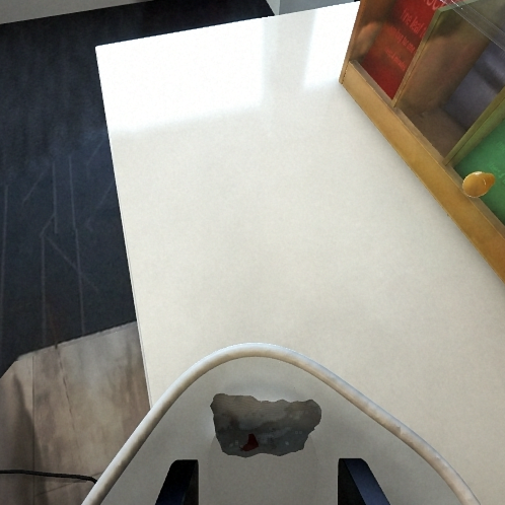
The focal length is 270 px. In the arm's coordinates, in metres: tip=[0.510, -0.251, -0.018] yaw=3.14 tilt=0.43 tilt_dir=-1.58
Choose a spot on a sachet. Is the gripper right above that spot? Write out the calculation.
Sachet: pixel (236, 435)
Spot straight below the gripper: (263, 453)
Offset right in the picture ≈ -0.010 m
Offset up in the picture ≈ 0.010 m
Picture right, in the arm's axes = (cos(yaw), sin(yaw)) = (cos(3.14), sin(3.14)) = (-1.000, 0.002)
Picture up, in the arm's axes = (-sin(yaw), cos(yaw)) = (-0.002, -1.000)
Move = offset right * picture right + offset up * picture up = -0.010 * (-1.000, 0.002) + 0.010 * (-0.002, -1.000) = (0.010, -0.010) m
Goal = tip + move = (0.510, -0.251) + (0.010, -0.010) = (0.520, -0.261) m
Distance to move = sqrt(0.010^2 + (-0.010)^2) = 0.014 m
Lined up (within 0.02 m)? 0.014 < 0.02, so yes
